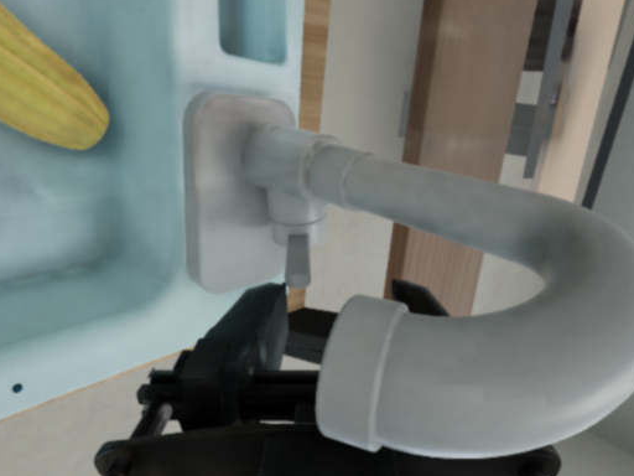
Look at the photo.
How much distance separates the camera from the yellow corn cob @ (68, 115)? Reply in plain English.
Answer:
I'd estimate 161 millimeters.
Does the camera see the spot at (547, 464) from a shorter distance than the spot at (50, 249)? Answer yes or no.
Answer:
Yes.
How far is it from the spot at (243, 244) over to the yellow corn cob @ (68, 115)? Reply in plain English.
Answer:
They're about 83 millimeters apart.
Give me the range from the camera to the spot at (473, 205). Reply in plain English.
Answer:
Around 105 millimeters.
How much distance separates the camera from the spot at (243, 244)? Reply in plain English.
Answer:
Approximately 189 millimeters.
Tell me the distance from the viewpoint to the spot at (318, 471). Reply in plain English.
Answer:
The camera is 78 millimeters from the spot at (318, 471).
